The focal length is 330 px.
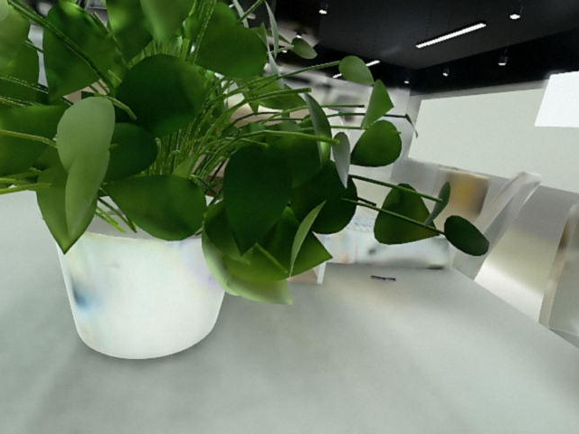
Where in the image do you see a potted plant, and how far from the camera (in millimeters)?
(167,242), 249 millimeters

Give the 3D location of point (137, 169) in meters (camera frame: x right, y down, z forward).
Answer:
(-0.096, -0.030, 0.219)

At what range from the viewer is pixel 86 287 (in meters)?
0.269

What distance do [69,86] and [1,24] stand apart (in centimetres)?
4.5

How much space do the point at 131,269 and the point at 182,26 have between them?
0.182 metres

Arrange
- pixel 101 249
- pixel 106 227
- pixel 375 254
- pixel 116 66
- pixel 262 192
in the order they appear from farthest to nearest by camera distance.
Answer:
1. pixel 375 254
2. pixel 116 66
3. pixel 106 227
4. pixel 101 249
5. pixel 262 192

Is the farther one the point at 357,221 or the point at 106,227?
the point at 357,221

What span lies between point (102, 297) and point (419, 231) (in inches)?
10.41

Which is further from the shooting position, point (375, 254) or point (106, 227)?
point (375, 254)

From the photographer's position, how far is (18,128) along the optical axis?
20.4 centimetres

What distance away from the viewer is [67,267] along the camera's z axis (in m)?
0.273

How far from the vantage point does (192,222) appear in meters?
0.241

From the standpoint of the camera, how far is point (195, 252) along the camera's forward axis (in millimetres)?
272

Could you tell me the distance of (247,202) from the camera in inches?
7.69

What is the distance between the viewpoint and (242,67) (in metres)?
0.263

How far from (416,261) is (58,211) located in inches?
22.71

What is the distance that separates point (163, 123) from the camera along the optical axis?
0.763ft

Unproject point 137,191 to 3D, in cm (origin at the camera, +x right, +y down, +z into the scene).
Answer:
(-9.6, -1.7, 21.9)
